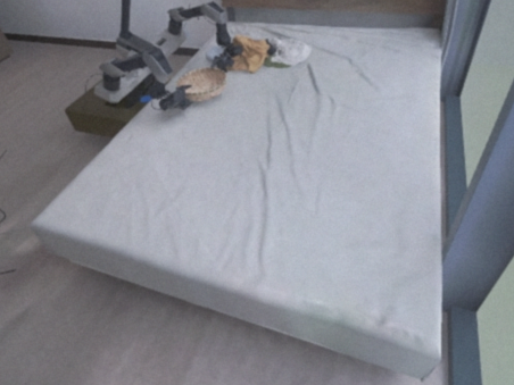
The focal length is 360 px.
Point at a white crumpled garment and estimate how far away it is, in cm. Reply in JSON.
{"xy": [291, 57], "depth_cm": 213.8}
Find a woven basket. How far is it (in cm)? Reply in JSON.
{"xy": [212, 92], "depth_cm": 188.7}
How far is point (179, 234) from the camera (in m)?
1.31
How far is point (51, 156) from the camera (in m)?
2.38
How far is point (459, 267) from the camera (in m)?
1.21
